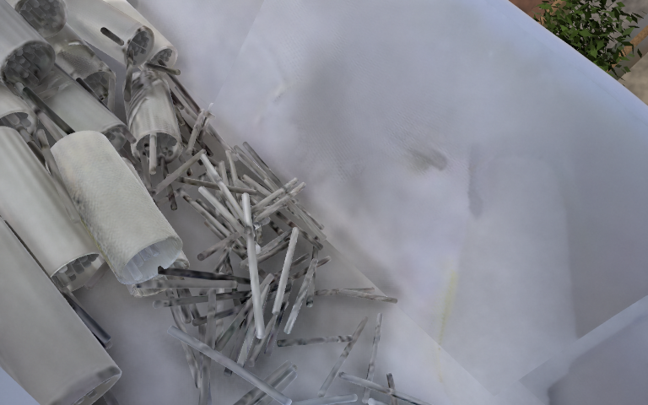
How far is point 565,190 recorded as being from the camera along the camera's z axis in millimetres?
192

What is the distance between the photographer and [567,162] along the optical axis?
189 millimetres

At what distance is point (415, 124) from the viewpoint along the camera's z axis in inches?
8.20

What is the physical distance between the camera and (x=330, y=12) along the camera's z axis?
8.21 inches

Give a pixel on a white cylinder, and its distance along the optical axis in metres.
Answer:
[131,220], 0.141 metres

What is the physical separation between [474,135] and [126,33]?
0.156 m

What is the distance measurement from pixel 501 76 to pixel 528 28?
21mm

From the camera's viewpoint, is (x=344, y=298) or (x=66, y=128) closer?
(x=66, y=128)

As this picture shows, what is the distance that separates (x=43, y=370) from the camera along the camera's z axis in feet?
0.391

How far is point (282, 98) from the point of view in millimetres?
231

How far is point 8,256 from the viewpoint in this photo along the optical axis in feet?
0.424

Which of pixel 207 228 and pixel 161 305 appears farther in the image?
pixel 207 228

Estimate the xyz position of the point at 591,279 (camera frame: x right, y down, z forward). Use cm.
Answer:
(10.4, 3.0, 19.7)

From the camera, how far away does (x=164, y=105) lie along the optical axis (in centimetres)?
21.4

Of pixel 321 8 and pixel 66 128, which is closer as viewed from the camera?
pixel 66 128

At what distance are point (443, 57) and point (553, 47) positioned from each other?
4.0cm

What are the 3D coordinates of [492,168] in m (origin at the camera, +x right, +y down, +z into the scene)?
(0.067, -0.014, 0.201)

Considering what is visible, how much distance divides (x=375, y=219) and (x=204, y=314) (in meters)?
0.089
